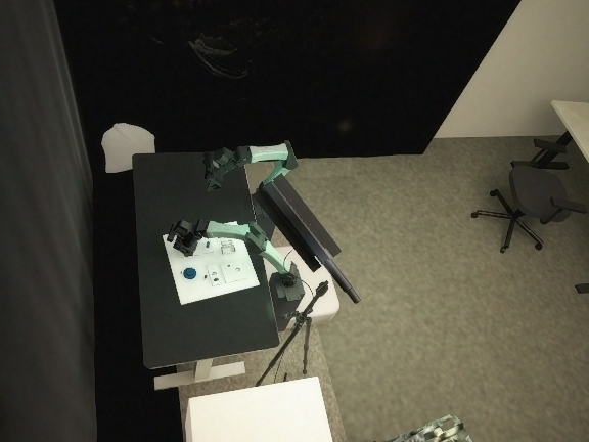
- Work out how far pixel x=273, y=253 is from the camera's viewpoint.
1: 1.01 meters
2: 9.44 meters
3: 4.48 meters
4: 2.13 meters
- 4: 2.13 meters
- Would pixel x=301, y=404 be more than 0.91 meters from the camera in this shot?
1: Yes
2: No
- 1: Yes
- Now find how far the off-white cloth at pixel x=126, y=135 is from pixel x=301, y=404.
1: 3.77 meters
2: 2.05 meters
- 2: 2.05 meters
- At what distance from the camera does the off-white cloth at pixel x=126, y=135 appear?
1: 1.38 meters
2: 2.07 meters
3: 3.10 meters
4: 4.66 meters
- 3: 3.10 meters
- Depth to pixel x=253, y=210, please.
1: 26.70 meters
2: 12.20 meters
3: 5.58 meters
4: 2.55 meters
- 4: 2.55 meters
